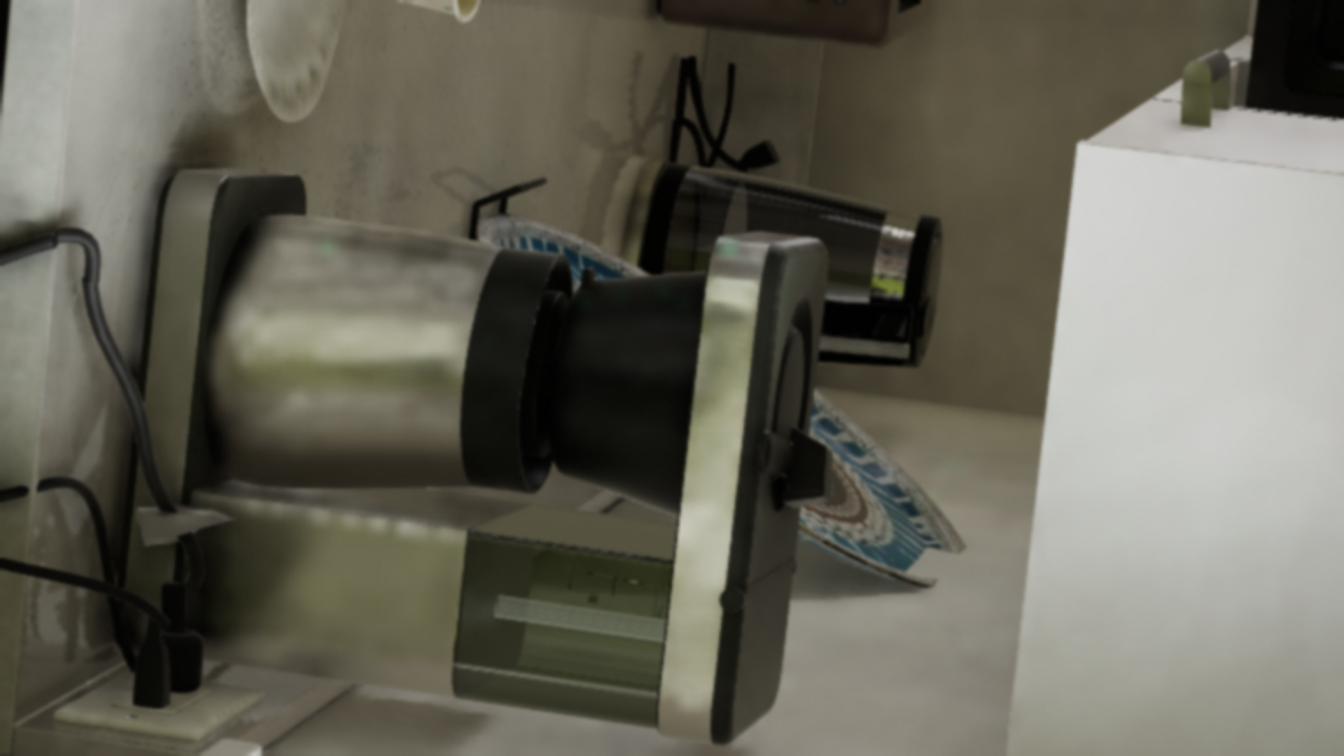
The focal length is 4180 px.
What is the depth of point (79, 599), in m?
2.192
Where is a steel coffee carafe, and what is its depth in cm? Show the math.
Pixel: (408, 387)
Endpoints: (208, 341), (522, 379)
Size in pixels = √((522 - 208)² + (379 - 341)²) = 316 px
Physical size ≈ 17.0 cm
Distance = focal length × physical size / size in pixels = 4180 × 17.0 / 316 = 224.9 cm
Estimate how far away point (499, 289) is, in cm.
221.1
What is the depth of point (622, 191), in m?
3.484
